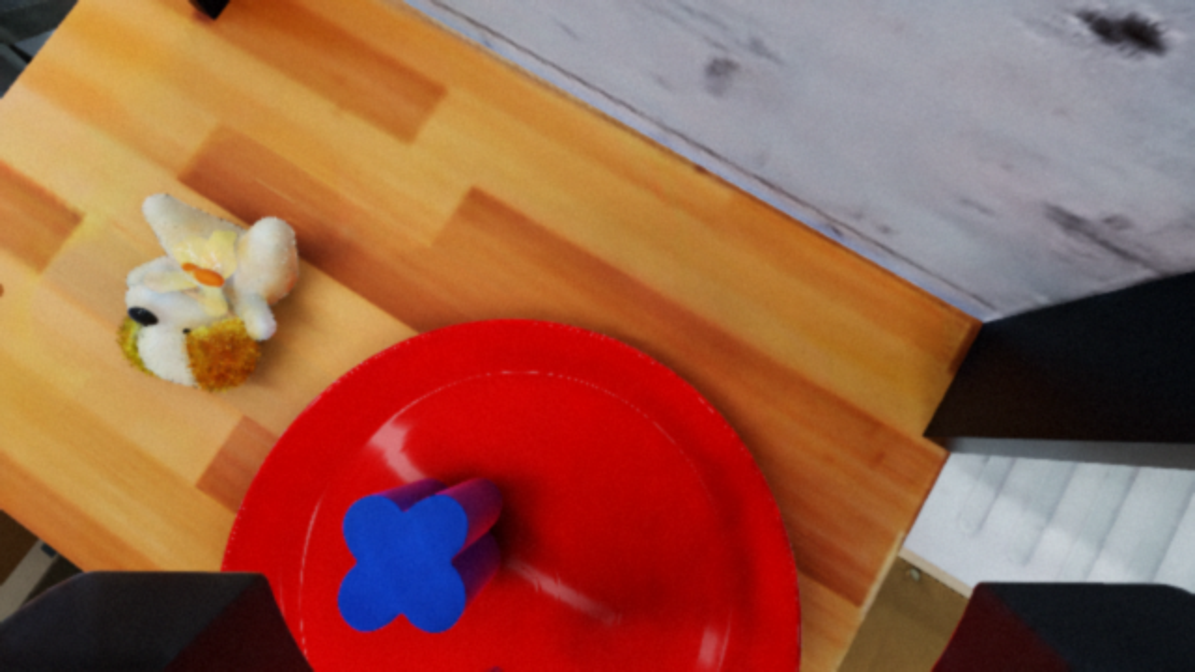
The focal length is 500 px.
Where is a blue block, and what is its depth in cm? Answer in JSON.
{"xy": [432, 583], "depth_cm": 13.4}
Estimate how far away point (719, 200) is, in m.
0.19
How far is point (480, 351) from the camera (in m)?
0.18
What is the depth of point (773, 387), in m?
0.18
